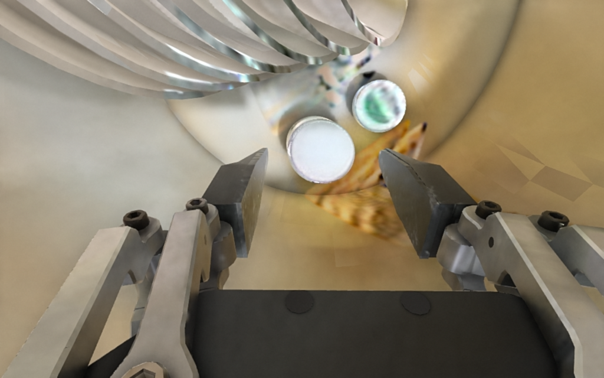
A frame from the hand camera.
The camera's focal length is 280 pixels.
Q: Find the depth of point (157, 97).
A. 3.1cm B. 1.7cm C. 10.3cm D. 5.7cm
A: C. 10.3cm
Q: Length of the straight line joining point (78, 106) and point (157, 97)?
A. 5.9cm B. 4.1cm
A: A. 5.9cm
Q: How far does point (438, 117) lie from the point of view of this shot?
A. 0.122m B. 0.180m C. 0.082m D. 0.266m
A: B. 0.180m
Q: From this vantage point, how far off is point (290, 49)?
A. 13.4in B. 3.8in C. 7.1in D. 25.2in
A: B. 3.8in
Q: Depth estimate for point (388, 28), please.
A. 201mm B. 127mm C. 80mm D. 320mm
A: B. 127mm
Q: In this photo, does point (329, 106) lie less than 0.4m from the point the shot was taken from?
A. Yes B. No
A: A. Yes
